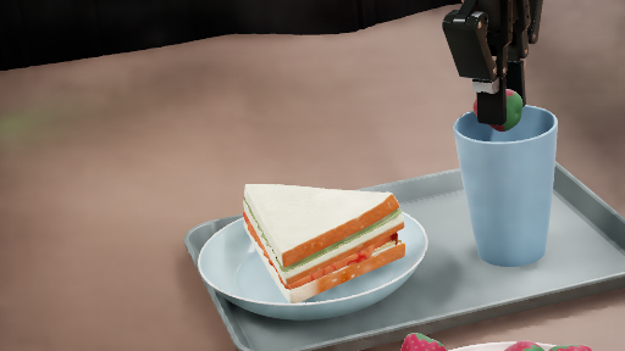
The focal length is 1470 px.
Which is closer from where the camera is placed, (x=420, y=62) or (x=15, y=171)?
(x=15, y=171)

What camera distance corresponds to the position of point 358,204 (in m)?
1.154

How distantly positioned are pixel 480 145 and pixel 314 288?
0.550 ft

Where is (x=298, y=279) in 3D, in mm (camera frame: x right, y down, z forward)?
(-11, 79, 1110)

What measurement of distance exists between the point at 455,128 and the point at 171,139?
441 mm

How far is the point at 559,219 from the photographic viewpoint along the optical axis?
1.246m

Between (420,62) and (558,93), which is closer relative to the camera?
(558,93)

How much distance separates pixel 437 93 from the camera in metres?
1.559

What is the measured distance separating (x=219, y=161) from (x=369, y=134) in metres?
0.153

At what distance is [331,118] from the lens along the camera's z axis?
1.522m

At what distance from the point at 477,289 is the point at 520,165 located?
0.341ft

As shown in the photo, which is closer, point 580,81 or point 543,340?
point 543,340

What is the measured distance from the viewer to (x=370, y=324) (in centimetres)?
111.5

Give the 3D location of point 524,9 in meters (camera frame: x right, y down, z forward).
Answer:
(0.162, -0.127, 1.121)

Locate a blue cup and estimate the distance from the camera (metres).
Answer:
[503,163], 1.128 metres

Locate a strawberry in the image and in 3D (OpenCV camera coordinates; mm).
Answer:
(515, 117), at (158, -45, 1143)

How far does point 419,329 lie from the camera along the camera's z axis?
108.7 cm

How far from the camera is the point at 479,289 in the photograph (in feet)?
3.769

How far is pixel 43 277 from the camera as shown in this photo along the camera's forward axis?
1252 mm

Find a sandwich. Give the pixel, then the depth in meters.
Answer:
(360,230), 1.143 meters
